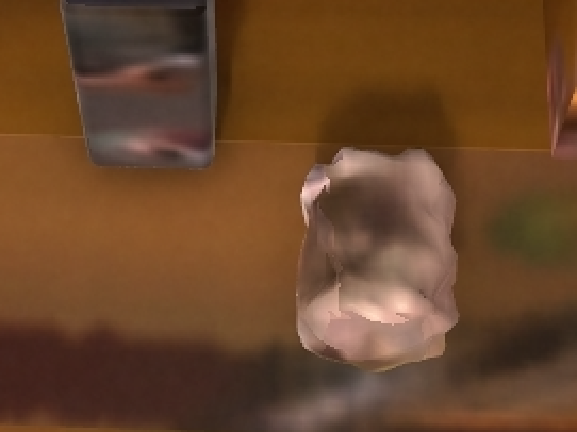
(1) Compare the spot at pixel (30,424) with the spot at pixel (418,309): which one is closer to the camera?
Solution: The spot at pixel (418,309)
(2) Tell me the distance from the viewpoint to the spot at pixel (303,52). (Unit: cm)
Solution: Roughly 54.1cm
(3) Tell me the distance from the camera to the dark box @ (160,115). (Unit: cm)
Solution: Roughly 48.6cm
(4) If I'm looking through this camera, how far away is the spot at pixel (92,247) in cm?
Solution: Roughly 52.3cm
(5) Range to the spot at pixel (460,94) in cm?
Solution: Roughly 53.5cm
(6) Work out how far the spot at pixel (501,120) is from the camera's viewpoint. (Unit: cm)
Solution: Roughly 53.1cm
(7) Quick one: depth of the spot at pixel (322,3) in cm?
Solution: Roughly 55.0cm
